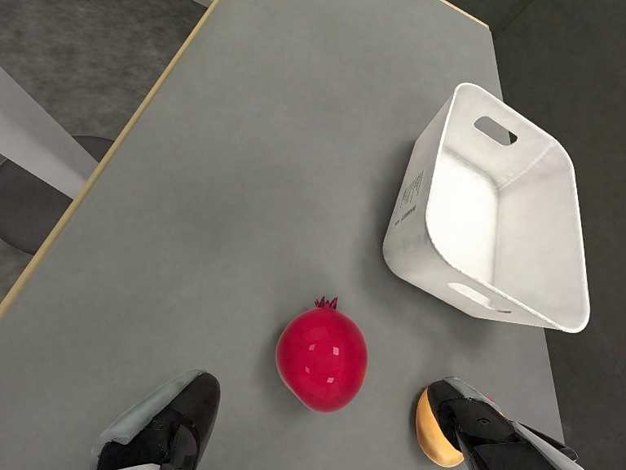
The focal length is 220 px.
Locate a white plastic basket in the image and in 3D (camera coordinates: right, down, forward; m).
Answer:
(513,257), at (0.282, 0.031, 0.306)

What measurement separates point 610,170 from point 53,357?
87.4 centimetres

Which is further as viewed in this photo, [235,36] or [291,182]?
[235,36]

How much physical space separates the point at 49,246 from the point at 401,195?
37.3cm

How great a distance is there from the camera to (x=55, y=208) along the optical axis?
0.673 m

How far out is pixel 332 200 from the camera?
0.940 ft

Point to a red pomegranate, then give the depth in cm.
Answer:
[320,374], 15.3 cm

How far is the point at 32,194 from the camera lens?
66.7cm

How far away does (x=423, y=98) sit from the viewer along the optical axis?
414mm

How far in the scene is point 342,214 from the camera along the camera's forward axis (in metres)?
0.284

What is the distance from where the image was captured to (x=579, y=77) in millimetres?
537

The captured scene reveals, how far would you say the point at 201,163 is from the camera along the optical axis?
0.252m

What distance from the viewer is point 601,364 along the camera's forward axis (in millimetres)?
380

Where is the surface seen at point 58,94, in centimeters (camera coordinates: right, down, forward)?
(-114.9, -63.5, 98.5)

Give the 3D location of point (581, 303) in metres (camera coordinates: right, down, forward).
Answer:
(0.278, 0.071, 0.226)

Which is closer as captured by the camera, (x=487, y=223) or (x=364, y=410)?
(x=364, y=410)

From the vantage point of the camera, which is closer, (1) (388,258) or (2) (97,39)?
(1) (388,258)

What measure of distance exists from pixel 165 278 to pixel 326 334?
0.524 ft

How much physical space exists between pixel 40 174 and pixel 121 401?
69.8 cm
